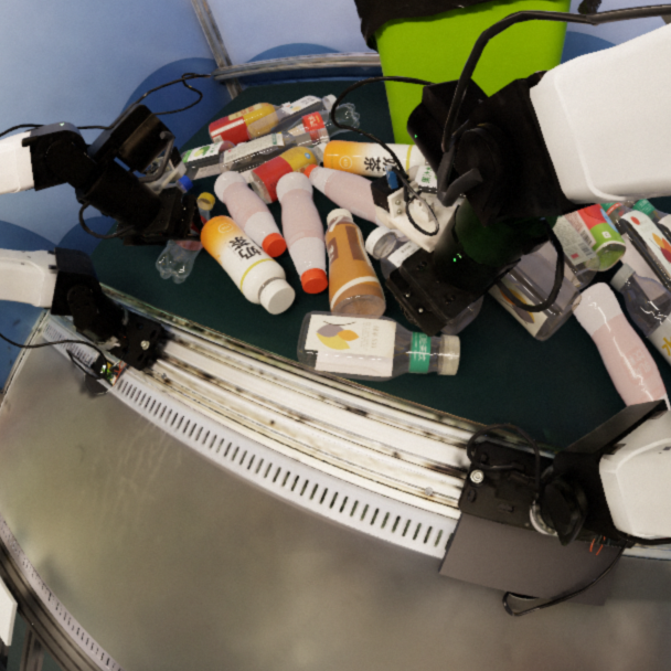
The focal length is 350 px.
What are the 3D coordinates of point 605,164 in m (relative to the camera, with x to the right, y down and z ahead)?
(0.092, -0.058, 0.085)

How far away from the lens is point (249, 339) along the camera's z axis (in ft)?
1.415

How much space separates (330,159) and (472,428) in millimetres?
430

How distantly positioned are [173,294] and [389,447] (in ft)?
1.246

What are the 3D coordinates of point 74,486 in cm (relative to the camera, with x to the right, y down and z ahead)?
(-37.9, 22.2, 38.2)

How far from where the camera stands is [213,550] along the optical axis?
0.320m

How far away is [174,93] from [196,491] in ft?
2.982

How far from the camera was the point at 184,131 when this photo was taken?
0.781 metres

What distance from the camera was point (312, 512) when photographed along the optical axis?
0.324 m

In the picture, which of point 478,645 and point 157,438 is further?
point 157,438

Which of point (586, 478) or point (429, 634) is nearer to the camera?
point (586, 478)

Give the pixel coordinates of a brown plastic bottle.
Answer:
[348, 278]

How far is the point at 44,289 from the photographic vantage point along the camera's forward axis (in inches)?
12.59

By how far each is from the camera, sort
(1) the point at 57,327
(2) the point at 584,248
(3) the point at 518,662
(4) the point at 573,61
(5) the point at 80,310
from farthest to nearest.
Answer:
(1) the point at 57,327 > (5) the point at 80,310 > (2) the point at 584,248 > (3) the point at 518,662 > (4) the point at 573,61

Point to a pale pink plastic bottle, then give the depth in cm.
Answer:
(594, 309), 30.7 cm

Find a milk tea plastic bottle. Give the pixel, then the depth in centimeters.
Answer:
(249, 258), 41.4 centimeters

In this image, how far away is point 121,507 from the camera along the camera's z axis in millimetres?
358

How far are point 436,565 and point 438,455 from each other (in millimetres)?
112

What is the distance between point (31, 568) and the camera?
327mm

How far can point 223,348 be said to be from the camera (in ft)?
1.425
